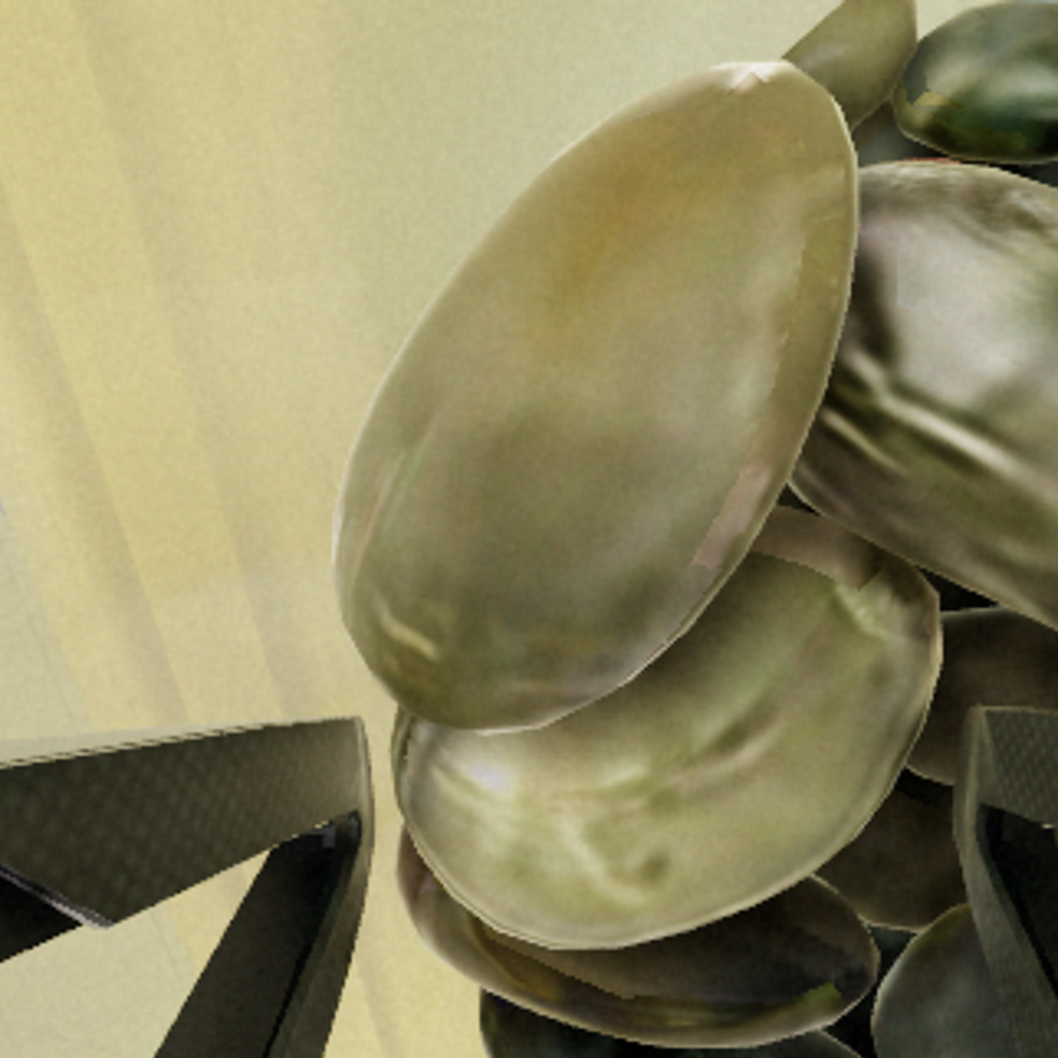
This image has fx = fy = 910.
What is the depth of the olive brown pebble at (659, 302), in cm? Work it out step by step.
Real size ~ 6.2 cm
Edge pixels: (417, 715), (797, 69)
Size in the image = sqrt((797 - 417)**2 + (715 - 69)**2) = 749 px
Distance = focal length * real size / size in the image = 910 * 6.2 / 749 = 7.5 cm
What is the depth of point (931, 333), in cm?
7.3
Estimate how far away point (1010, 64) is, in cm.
8.0
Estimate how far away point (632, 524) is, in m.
0.070
